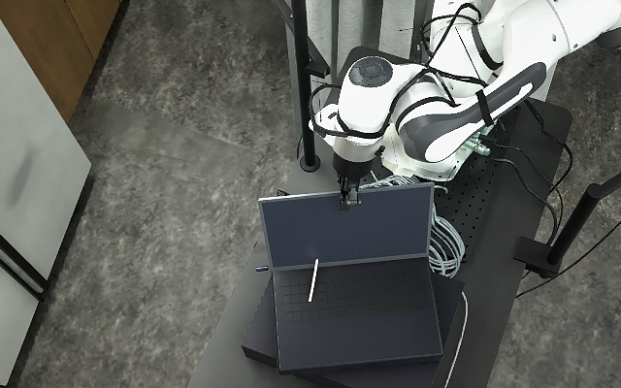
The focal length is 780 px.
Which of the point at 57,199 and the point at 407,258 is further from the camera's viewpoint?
the point at 57,199

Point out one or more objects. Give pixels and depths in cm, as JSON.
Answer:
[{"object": "laptop", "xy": [362, 298], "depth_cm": 163.8}]

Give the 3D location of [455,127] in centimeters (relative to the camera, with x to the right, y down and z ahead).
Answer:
(23.0, -10.6, 124.2)

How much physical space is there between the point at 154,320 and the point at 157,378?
209 mm

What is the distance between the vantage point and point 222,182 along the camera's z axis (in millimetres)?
3015

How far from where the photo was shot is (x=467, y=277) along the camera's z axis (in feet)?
5.87

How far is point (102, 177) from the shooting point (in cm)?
304.8

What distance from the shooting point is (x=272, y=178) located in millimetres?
3012

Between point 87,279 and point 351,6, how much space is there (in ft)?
4.65

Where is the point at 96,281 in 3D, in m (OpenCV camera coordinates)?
(-0.784, 0.322, 2.865)

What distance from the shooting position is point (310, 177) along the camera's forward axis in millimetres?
1924

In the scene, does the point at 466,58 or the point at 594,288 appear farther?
the point at 594,288

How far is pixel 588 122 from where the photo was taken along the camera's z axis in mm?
3052

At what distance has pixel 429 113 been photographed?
49.21 inches

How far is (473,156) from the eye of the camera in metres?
1.91

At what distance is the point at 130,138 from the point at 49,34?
0.54m

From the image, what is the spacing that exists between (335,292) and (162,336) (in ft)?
4.24

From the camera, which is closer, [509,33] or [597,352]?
[509,33]
